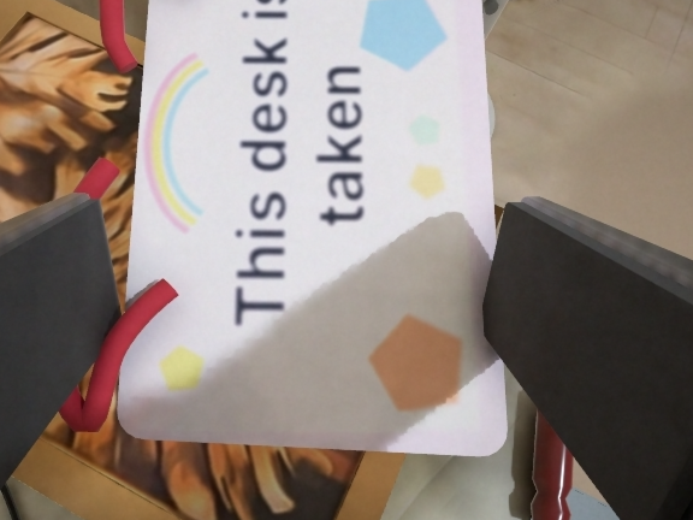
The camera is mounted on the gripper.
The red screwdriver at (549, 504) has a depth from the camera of 10.4 in.
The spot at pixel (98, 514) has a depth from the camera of 6.3 in.
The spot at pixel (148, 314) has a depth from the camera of 3.3 in.
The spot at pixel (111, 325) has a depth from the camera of 3.3 in.
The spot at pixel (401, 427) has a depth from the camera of 3.5 in.
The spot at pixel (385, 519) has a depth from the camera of 10.3 in.
